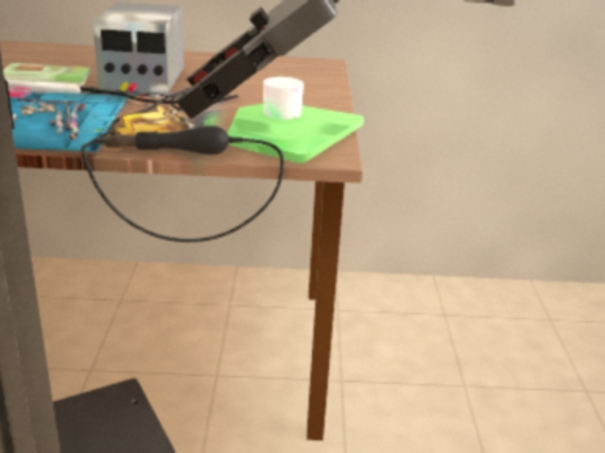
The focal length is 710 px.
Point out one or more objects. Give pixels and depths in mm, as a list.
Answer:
- blue silicone mat (37, 137): 1311 mm
- pale green box (44, 76): 1536 mm
- grey power supply (155, 46): 1538 mm

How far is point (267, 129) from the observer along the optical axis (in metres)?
1.366

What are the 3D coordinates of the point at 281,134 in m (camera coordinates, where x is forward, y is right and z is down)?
(1.348, -0.040, -0.174)

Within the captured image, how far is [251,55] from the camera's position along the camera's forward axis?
3.731ft

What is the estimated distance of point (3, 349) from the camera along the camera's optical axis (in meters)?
0.566

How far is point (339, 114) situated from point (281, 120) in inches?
5.24

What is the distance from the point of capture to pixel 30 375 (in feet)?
2.237

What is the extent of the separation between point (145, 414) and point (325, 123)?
645mm

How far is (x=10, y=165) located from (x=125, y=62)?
1.029 meters

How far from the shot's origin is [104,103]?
150.0cm

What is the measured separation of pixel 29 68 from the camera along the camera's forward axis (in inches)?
61.25

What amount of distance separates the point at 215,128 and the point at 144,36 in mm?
394

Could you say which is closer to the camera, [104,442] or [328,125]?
[104,442]

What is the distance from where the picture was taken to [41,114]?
55.98 inches

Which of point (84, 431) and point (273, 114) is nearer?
point (84, 431)

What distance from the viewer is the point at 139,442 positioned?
43.58 inches

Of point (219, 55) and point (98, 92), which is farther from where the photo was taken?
point (98, 92)

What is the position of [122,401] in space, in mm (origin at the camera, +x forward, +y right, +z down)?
(1186, -298, 290)
